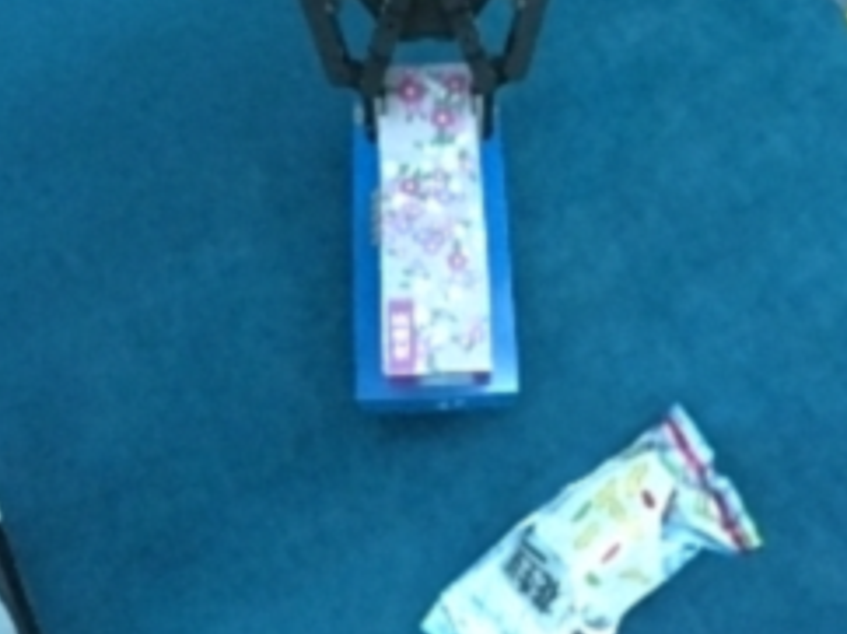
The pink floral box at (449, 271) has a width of 5.7 cm.
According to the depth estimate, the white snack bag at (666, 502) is 43.5 cm from the camera.
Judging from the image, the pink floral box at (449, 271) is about 19.1 cm long.
